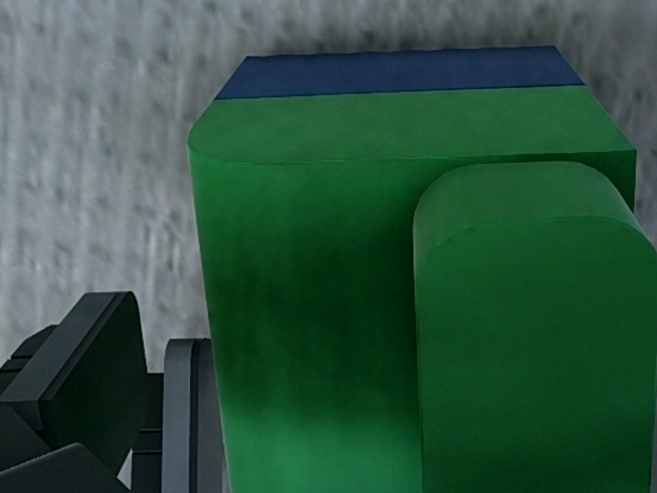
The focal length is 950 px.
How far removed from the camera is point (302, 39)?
0.190m

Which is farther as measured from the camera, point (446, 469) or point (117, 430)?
point (117, 430)

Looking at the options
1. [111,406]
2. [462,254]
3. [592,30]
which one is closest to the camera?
[462,254]

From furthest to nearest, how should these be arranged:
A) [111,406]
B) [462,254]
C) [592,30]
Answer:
[592,30] > [111,406] > [462,254]

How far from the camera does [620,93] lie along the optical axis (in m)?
0.187

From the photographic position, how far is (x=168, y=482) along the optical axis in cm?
17.9

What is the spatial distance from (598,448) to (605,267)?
0.024 m

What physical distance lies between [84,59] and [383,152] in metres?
0.096

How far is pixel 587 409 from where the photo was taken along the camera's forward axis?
112mm

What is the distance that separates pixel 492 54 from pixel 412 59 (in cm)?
1.6

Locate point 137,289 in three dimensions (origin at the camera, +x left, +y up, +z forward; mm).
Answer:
(43, -9, 216)

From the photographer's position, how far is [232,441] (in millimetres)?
149

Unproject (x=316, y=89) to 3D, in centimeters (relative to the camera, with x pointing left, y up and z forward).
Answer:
(0.2, 2.7, 16.2)

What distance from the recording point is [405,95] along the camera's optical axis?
0.506ft

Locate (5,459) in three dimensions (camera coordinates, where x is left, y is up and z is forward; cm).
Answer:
(3.3, -2.2, 10.2)

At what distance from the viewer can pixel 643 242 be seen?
10.3cm

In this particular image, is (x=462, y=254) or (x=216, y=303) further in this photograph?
(x=216, y=303)

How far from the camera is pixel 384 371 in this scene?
0.443 feet

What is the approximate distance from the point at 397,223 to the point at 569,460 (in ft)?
0.122

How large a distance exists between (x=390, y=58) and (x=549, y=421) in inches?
3.59

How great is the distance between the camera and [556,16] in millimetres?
183

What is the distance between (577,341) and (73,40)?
13.1cm

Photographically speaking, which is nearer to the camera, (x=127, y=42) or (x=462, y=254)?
(x=462, y=254)
